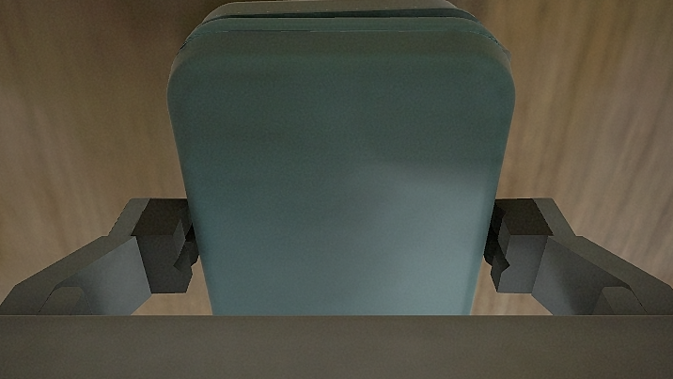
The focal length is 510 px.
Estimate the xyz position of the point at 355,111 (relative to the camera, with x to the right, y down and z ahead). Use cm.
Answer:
(0.4, -1.6, 10.5)

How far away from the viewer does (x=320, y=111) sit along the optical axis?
10.5cm

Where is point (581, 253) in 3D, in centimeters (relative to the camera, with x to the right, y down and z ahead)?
(5.1, 1.3, 10.6)

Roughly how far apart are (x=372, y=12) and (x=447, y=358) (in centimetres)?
8.0

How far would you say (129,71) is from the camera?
157 millimetres

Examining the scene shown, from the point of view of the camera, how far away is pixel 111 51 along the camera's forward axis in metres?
0.154

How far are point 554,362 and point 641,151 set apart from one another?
13.6cm

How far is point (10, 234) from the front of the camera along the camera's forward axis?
190 mm

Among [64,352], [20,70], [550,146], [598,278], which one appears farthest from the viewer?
[550,146]

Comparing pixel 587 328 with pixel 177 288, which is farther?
pixel 177 288

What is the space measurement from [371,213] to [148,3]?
0.089m

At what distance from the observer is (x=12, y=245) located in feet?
0.633

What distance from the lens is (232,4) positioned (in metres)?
0.129

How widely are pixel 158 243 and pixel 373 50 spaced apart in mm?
63

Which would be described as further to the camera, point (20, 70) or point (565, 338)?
point (20, 70)

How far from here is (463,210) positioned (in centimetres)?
12.0

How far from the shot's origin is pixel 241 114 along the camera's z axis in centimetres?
10.6
